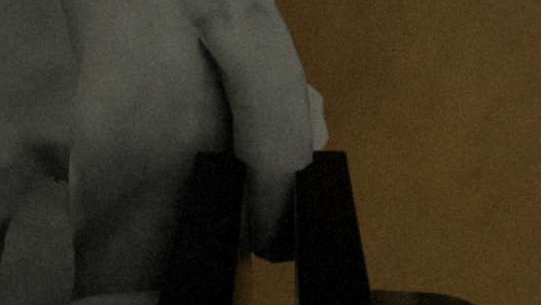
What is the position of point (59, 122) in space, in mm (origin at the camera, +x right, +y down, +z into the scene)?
(-21, -3, 69)

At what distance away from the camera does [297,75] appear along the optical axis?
0.279 feet

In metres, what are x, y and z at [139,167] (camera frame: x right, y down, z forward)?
(-0.016, 0.002, 0.084)

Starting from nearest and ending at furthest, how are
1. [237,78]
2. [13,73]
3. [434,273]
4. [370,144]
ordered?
1. [13,73]
2. [237,78]
3. [370,144]
4. [434,273]

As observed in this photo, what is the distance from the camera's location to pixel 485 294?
0.241m

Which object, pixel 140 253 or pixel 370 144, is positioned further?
pixel 370 144

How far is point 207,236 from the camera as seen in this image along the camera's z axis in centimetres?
7.1

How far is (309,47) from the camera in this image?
0.662ft

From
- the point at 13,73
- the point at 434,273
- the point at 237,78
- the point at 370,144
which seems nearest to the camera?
the point at 13,73

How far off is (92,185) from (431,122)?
0.499 ft

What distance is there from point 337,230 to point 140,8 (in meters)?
0.033

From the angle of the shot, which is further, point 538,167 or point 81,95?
point 538,167

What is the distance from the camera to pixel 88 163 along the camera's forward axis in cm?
7.6

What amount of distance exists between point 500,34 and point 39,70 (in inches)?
6.39

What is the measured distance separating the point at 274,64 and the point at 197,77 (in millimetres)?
11

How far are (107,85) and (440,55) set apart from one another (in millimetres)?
146

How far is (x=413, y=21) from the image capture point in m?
0.198

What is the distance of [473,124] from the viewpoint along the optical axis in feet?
0.696

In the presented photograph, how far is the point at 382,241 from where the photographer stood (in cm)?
23.2

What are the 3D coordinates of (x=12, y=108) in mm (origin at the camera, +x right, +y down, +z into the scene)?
(-24, -4, 65)

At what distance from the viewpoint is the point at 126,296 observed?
0.220 feet

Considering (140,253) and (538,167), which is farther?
(538,167)
